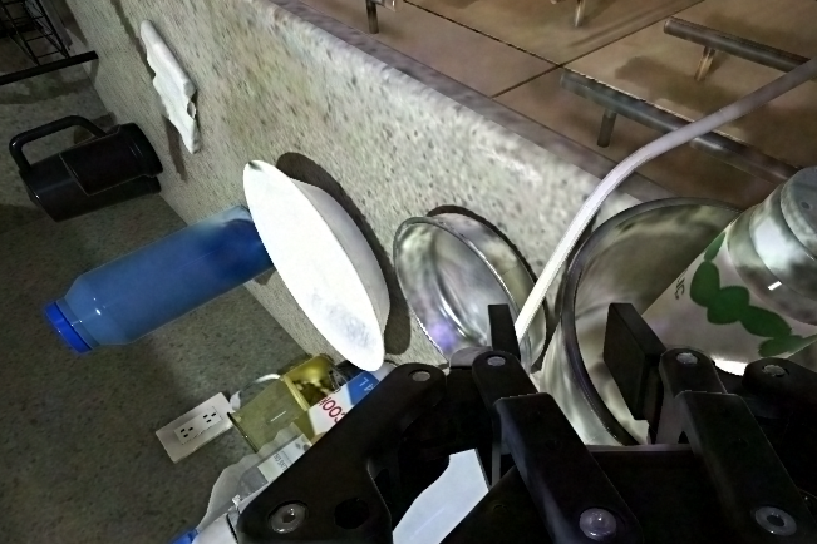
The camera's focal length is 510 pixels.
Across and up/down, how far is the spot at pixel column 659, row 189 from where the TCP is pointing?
5.9 cm to the right and 3.1 cm up should do it.
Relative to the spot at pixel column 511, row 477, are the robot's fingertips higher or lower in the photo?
In the photo, the robot's fingertips appear higher than the spot at pixel column 511, row 477.
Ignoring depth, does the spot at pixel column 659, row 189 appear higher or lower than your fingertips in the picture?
The spot at pixel column 659, row 189 is higher in the picture.
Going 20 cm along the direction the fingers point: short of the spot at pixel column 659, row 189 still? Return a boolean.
false
